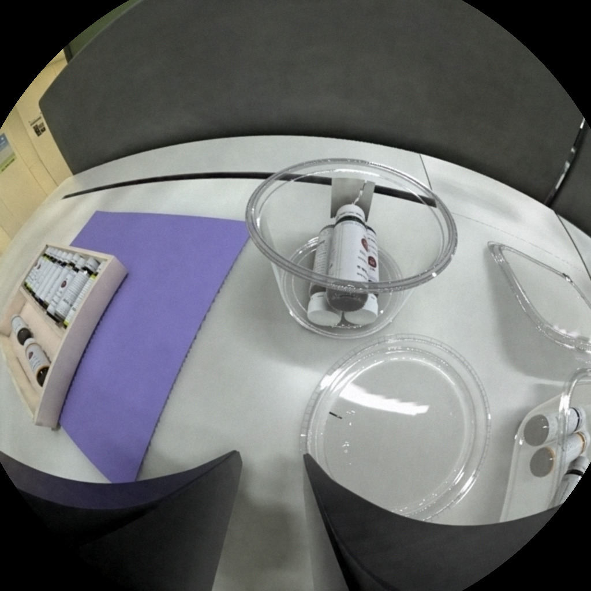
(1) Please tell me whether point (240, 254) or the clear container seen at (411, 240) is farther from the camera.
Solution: point (240, 254)
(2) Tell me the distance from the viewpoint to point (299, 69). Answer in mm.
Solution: 263 millimetres
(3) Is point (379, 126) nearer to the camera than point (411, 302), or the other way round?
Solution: point (411, 302)
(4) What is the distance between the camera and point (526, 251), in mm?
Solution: 185 millimetres
